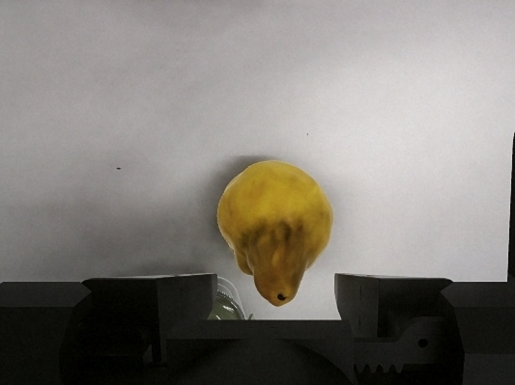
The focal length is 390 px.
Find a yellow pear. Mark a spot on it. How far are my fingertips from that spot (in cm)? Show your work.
Where the fingertips would meet: pixel (275, 280), depth ~ 20.8 cm
Yellow pear: pixel (278, 200), depth ~ 21.8 cm
Forward = object depth - fingertip depth = 21.8 - 20.8 = 1.0 cm
Right of the fingertips ~ 0.1 cm
Down from the fingertips ~ -4.2 cm
Straight-line distance = sqrt(forward**2 + right**2 + down**2) = sqrt(1.0**2 + 0.1**2 + (-4.2)**2) = 4.3 cm
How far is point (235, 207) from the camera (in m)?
0.225
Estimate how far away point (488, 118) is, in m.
0.265
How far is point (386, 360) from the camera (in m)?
0.120
